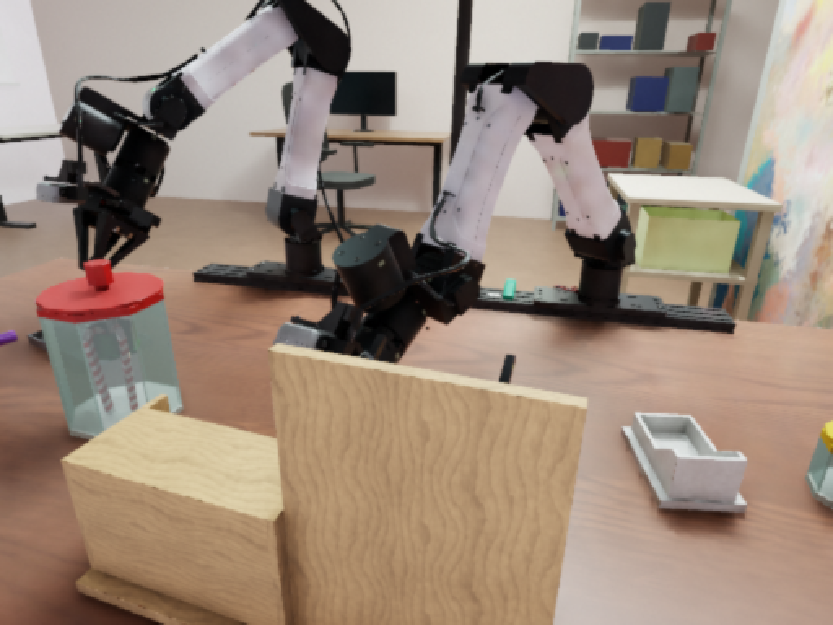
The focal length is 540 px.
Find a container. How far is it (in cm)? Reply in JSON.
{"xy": [662, 445], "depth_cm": 53.4}
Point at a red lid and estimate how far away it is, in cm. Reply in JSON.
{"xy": [130, 292], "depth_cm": 53.1}
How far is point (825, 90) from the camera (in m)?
1.622
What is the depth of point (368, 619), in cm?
32.3
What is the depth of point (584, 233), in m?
0.774
